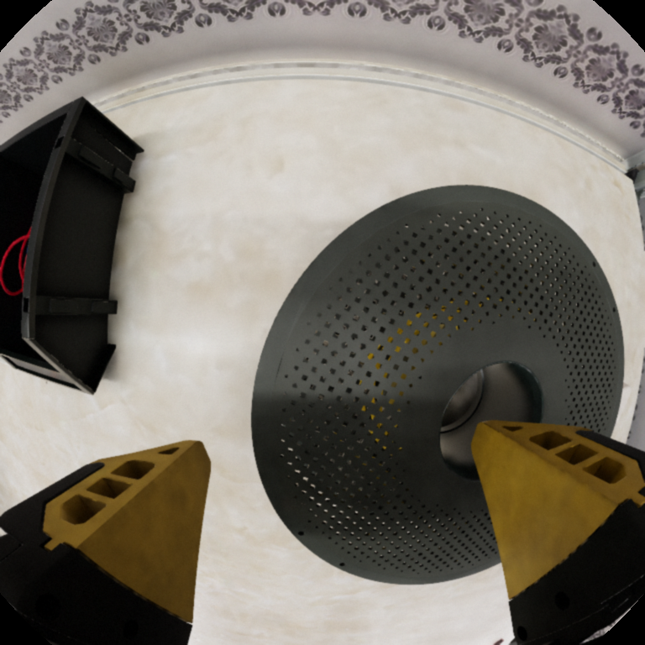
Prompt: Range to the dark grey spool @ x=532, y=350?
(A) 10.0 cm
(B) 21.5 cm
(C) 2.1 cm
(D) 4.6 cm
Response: A

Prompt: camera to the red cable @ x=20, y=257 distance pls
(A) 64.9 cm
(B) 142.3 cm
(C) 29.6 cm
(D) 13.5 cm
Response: D

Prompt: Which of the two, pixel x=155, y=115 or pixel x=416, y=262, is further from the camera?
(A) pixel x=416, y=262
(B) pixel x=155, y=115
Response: B

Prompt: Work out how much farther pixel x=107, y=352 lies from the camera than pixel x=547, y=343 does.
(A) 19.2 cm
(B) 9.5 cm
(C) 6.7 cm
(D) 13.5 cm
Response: C

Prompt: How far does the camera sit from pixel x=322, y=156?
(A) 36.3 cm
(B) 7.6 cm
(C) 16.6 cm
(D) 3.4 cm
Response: C

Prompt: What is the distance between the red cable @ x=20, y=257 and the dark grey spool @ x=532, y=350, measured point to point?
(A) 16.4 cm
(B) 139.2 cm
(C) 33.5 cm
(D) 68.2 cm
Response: C

